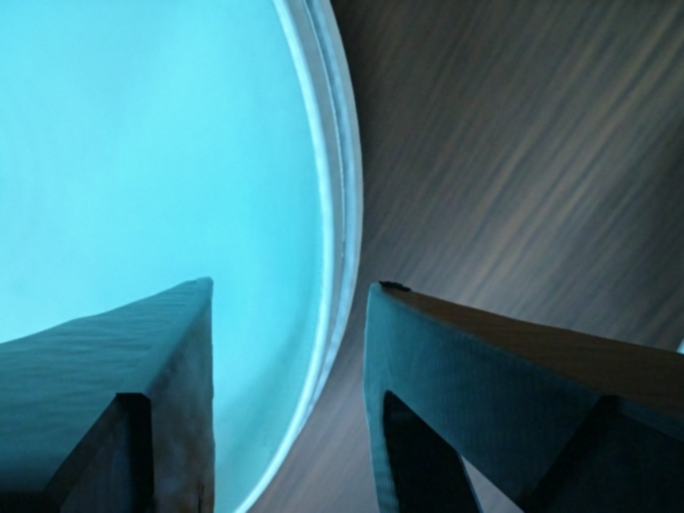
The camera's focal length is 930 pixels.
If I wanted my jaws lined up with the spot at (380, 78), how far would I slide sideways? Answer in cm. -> right: 2 cm
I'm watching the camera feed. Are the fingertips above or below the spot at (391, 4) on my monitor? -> below
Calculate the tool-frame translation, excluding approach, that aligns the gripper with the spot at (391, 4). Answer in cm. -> right: 2 cm, up: 3 cm
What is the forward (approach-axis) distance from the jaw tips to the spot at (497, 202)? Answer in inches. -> 2 in
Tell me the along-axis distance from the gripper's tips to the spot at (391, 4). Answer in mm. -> 60 mm
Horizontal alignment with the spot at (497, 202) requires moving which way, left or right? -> right
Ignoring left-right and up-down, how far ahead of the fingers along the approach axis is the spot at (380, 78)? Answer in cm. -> 6 cm
